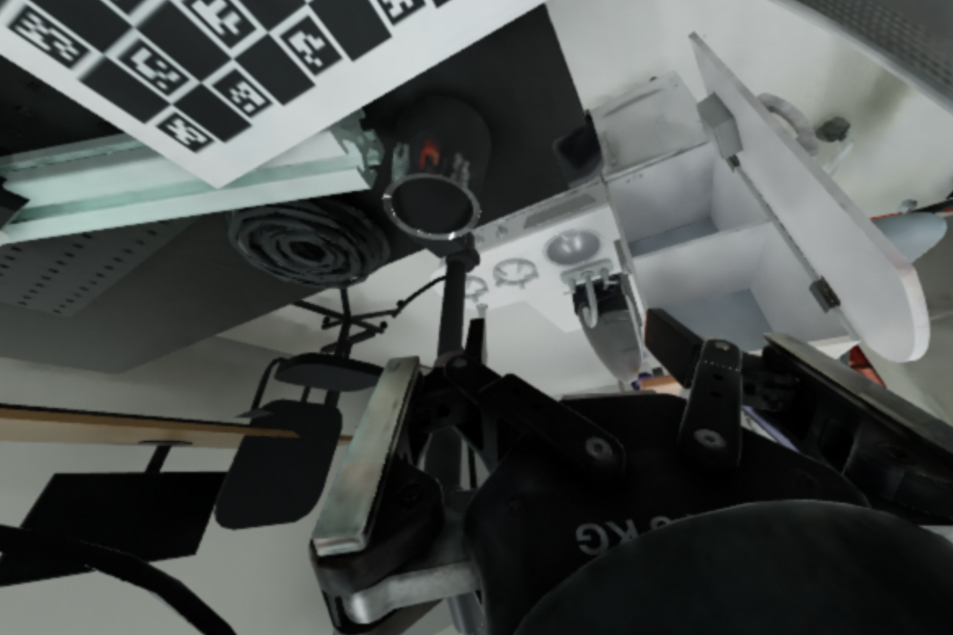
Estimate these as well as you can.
vertical error from the gripper axis to point (x=17, y=71), wrist view:
Up: 5.1 inches.
lateral correction for point (x=17, y=71):
Left.
TCP lateral offset to point (x=13, y=139):
Left: 13.1 inches.
claw tip to point (x=322, y=175) distance:
6.2 inches.
